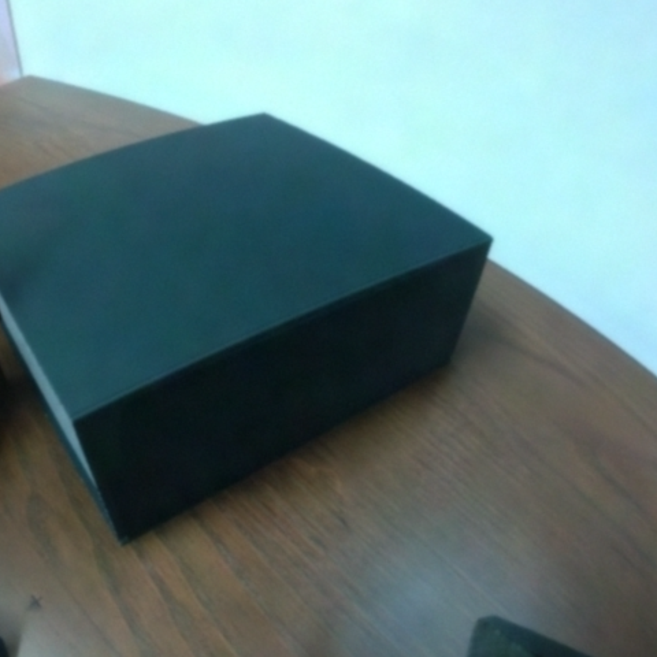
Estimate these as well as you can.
Question: which of the surface at 197,134 and the dark container at 144,251 does the camera see from farther away
Use a full sentence.
Answer: Between the surface at 197,134 and the dark container at 144,251, the one lying at greater depth is the surface at 197,134.

Question: How far away from the viewer does the surface at 99,597 sit, in cm? Use a full sentence.
Answer: The range from the camera to the surface at 99,597 is 18.0 centimetres.

Question: What's the camera's distance to the surface at 48,196, in cm? Use a full sentence.
Answer: Seen from the camera, the surface at 48,196 lies at a depth of 24.8 centimetres.

Question: Distance of the surface at 654,43 from camera < 60 centimetres? (Y/N)
Answer: Y

Question: am i right that the surface at 158,378 is further from camera than the surface at 600,363
(Y/N)
Answer: N

Question: What is the distance between the camera and the surface at 130,486, in cm? Use a full sentence.
Answer: The depth of the surface at 130,486 is 18.1 centimetres.

Question: Estimate the distance that separates the surface at 600,363 and the dark container at 144,251. [cm] Use a full sentence.
Answer: The distance from the surface at 600,363 to the dark container at 144,251 is 28.1 centimetres.

